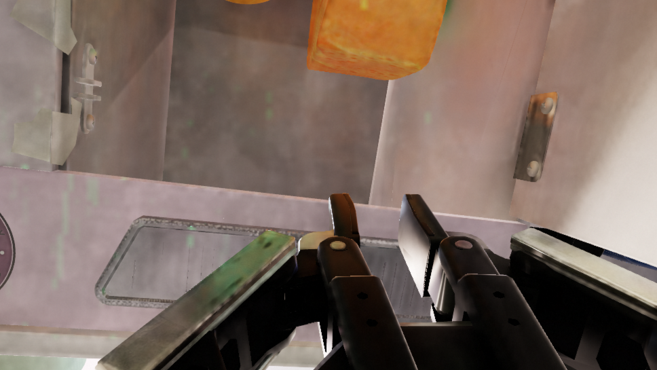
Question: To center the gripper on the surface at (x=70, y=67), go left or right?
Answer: left

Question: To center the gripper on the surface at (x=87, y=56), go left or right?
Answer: left

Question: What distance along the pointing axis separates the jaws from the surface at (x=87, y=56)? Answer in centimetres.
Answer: approx. 7.7 centimetres

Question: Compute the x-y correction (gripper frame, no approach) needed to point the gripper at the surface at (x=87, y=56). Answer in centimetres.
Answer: 13.0 centimetres to the left; 5.0 centimetres up

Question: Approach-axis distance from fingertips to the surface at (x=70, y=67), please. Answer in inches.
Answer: approx. 2.4 inches

